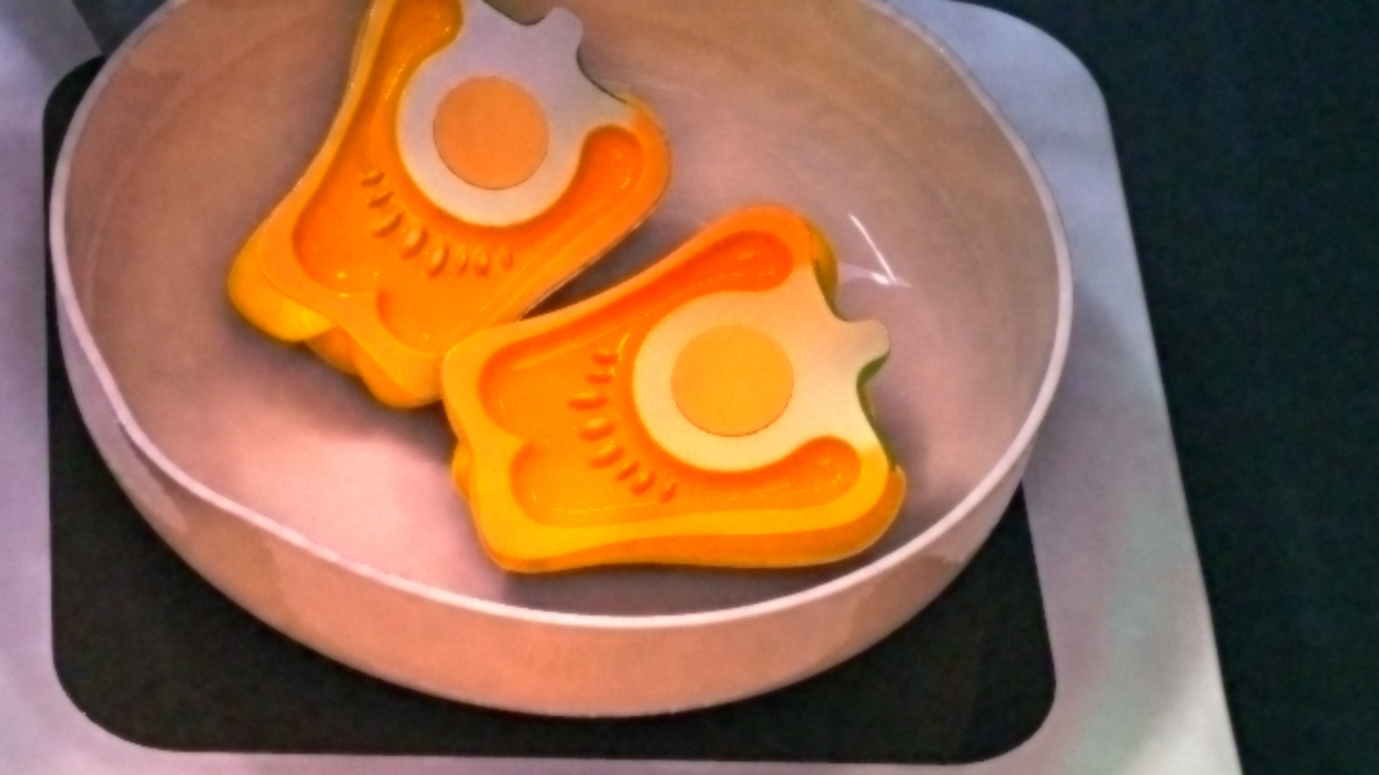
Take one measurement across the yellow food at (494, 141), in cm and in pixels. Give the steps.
Real span ≈ 5.3 cm
Endpoints: (366, 385), (564, 9)
Span in pixels = √((564 - 366)² + (385 - 9)²) = 425 px
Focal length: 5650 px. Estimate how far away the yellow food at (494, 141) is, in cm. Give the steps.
Depth = focal length · real span / span in pixels = 5650 · 5.3 / 425 = 70.5 cm
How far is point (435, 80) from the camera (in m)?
0.66
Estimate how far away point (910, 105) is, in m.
0.68
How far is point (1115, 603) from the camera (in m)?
0.66
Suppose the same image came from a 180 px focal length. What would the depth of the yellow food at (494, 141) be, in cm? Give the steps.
Depth = focal length · real span / span in pixels = 180 · 5.3 / 425 = 2.2 cm
